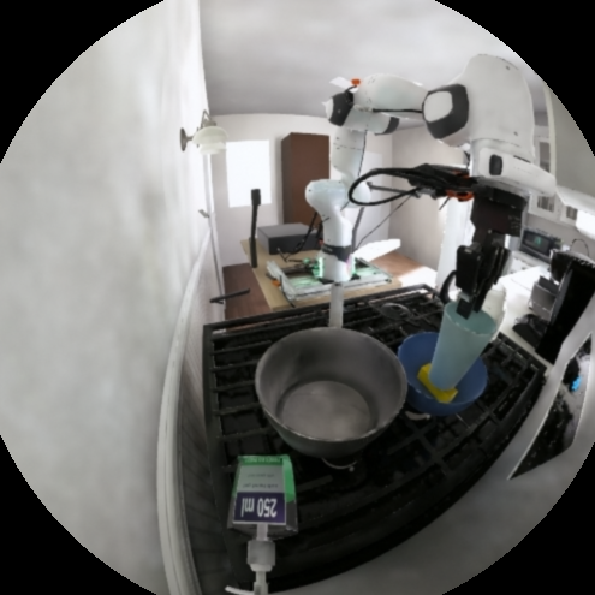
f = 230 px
Prompt: Which has more distance from the camera: the steel saucepan located at [301, 393] or the light teal cup located at [448, 351]?
Response: steel saucepan

Prompt: What is the distance between the camera and pixel [77, 182]? [inches] A rough figure will do.
Response: 6

Prompt: How far off is the steel saucepan located at [301, 393] from the light teal cup located at [448, 351]? [inches] A rough figure will do.
Response: 9

